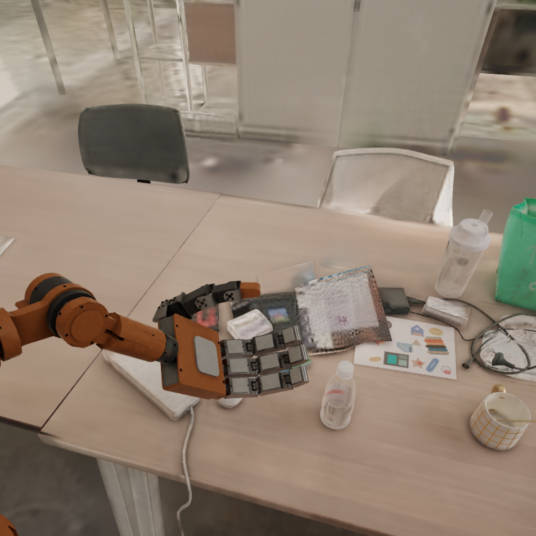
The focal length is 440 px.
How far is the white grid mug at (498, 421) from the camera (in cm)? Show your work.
True span ≈ 11.2 cm
Edge pixels: (482, 443), (517, 398)
Span in the image = √((517 − 482)² + (443 − 398)²) = 57 px
Depth = focal length × true span / span in the image = 440 × 11.2 / 57 = 86.5 cm
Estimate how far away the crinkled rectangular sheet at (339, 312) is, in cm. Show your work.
True span ≈ 21.8 cm
Edge pixels: (297, 324), (381, 302)
Span in the image = √((381 − 297)² + (324 − 302)²) = 87 px
Depth = focal length × true span / span in the image = 440 × 21.8 / 87 = 110.3 cm
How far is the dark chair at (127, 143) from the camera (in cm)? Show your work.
True span ≈ 47.0 cm
Edge pixels: (78, 143), (186, 143)
Span in the image = 186 − 78 = 108 px
Depth = focal length × true span / span in the image = 440 × 47.0 / 108 = 191.5 cm
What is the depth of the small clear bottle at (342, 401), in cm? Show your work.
True span ≈ 6.0 cm
Edge pixels: (323, 397), (353, 404)
Span in the image = √((353 − 323)² + (404 − 397)²) = 31 px
Depth = focal length × true span / span in the image = 440 × 6.0 / 31 = 85.2 cm
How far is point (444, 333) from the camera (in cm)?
108.6
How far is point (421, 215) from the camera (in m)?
1.49
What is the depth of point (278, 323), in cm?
110.9
